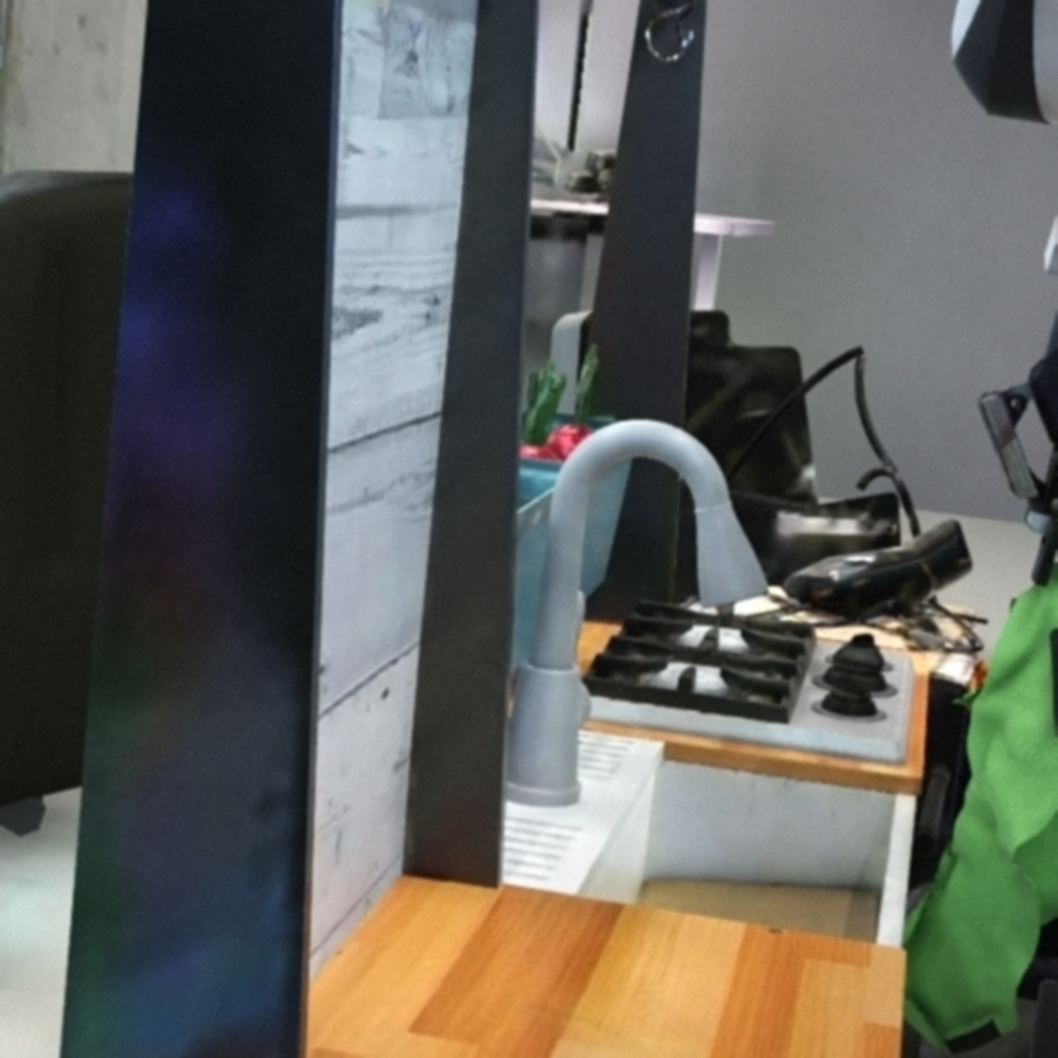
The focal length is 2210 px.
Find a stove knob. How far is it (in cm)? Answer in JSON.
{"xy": [850, 701], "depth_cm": 144.8}
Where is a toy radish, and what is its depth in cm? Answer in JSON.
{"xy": [543, 399], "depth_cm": 150.5}
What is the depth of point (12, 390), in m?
2.705
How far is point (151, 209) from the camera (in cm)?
71.3
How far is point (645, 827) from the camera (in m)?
1.385
